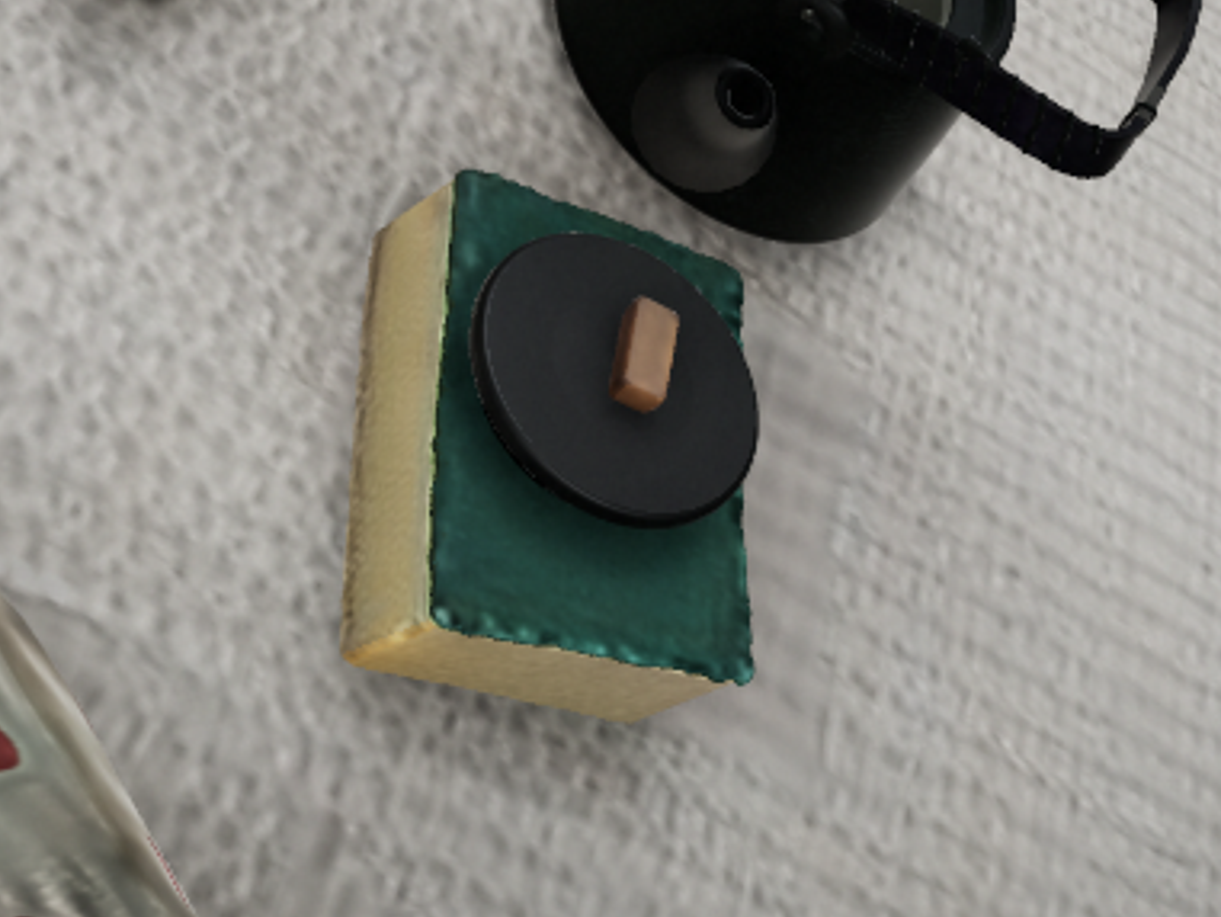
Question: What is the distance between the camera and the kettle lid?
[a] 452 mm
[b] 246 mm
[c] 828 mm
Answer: a

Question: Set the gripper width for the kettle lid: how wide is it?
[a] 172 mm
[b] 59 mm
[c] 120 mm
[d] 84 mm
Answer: b

